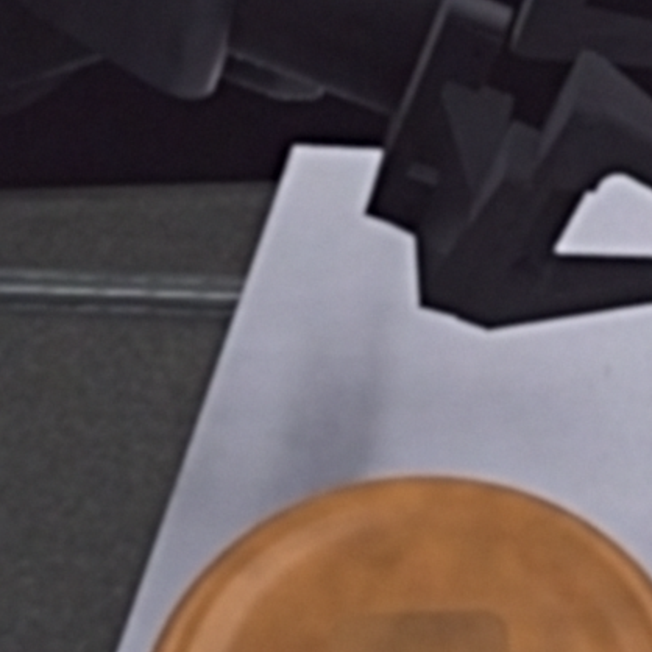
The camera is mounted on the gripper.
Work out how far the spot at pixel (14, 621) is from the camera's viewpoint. 119.4 cm
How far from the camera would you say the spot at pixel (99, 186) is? 164.9 cm
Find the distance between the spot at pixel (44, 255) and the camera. 159.5 cm
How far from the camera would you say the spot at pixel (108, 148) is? 160.1 cm
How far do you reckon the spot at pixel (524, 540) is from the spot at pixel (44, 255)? 154.5 cm
